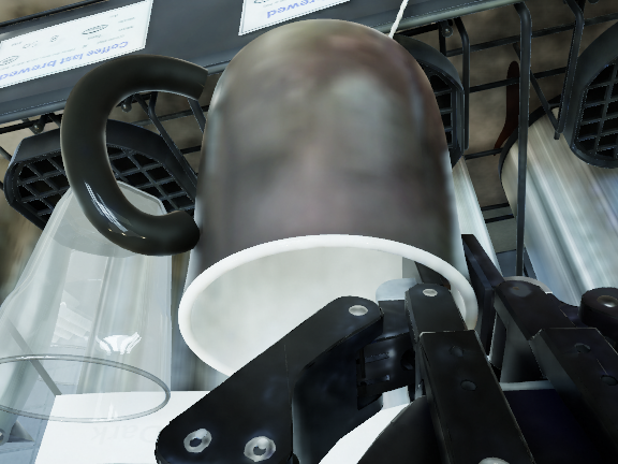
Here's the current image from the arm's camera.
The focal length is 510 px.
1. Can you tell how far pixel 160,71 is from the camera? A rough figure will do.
16 centimeters.
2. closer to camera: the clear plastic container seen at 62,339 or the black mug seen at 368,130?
The black mug.
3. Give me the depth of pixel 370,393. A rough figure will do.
12 centimeters.
